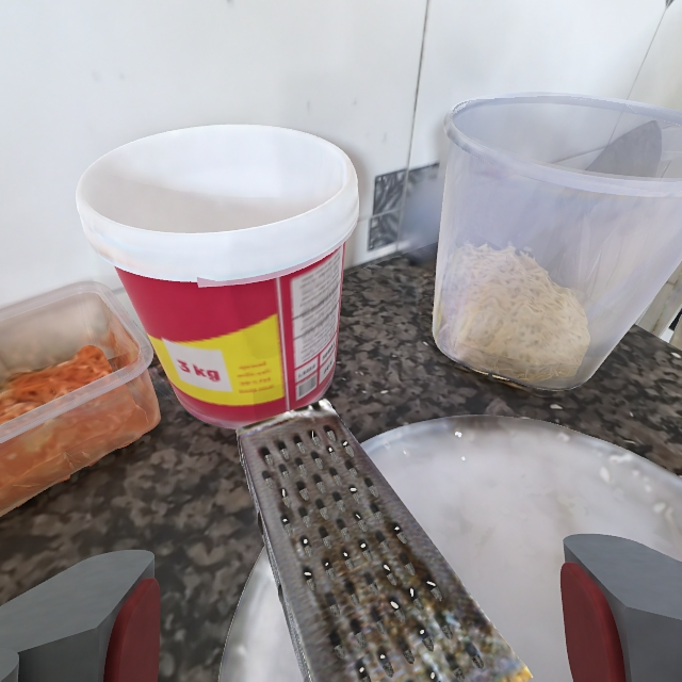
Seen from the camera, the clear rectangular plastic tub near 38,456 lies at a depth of 28.2cm.
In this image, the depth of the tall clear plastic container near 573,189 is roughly 25.0cm.
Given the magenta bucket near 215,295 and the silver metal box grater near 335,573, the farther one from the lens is the magenta bucket.
